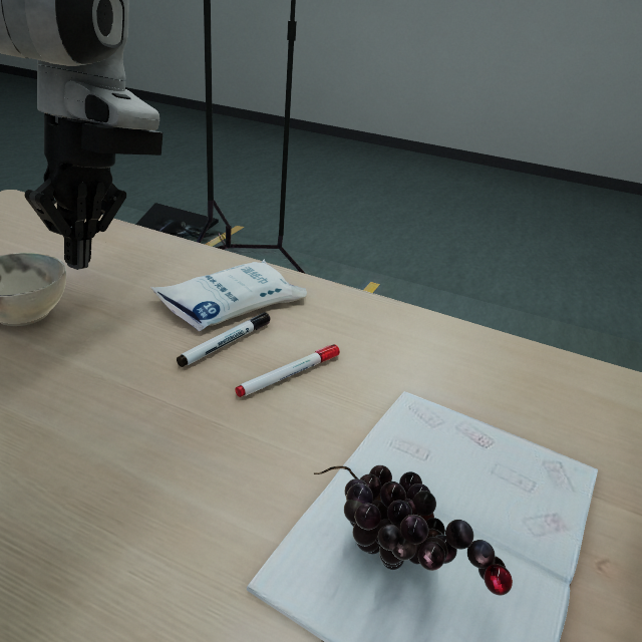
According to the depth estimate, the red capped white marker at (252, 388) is 60.1cm from the camera.
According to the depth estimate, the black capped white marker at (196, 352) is 64.1cm from the camera.
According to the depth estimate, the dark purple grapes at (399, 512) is 39.6cm from the camera.
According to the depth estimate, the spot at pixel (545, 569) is 44.8cm from the camera.
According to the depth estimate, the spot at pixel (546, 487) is 52.3cm from the camera.
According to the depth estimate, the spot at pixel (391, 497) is 41.7cm from the camera.
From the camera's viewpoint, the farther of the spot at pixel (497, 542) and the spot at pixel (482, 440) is the spot at pixel (482, 440).
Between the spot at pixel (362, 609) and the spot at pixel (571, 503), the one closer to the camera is the spot at pixel (362, 609).
